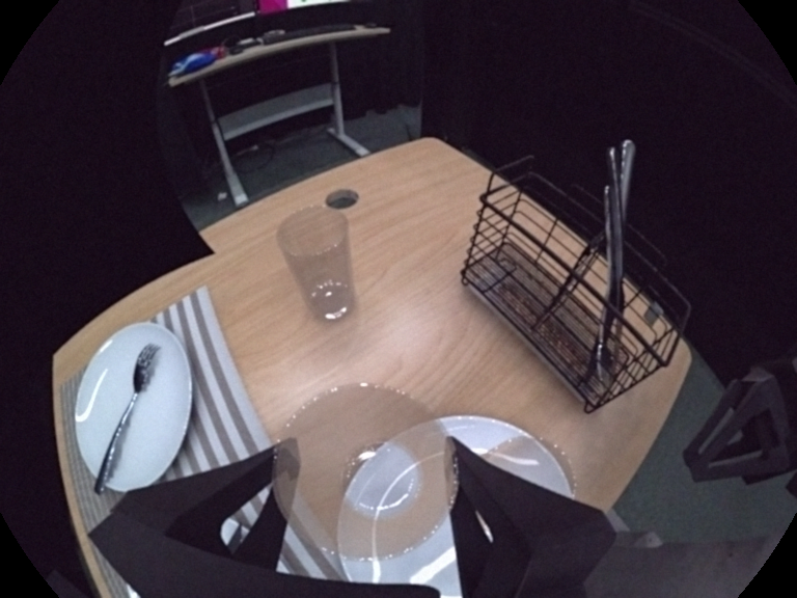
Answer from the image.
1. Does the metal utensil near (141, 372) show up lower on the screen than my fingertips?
No.
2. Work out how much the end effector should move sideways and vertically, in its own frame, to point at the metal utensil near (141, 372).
In the gripper's own frame, pointing the fingers straight at the metal utensil near (141, 372) calls for a shift of 0.276 m to the left and 0.050 m down.
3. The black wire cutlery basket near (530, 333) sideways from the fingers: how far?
Taken left-right from the claw, the black wire cutlery basket is located 0.137 m to the right.
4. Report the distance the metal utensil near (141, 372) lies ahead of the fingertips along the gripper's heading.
The approach-axis offset between the TCP and the metal utensil near (141, 372) is 0.137 m.
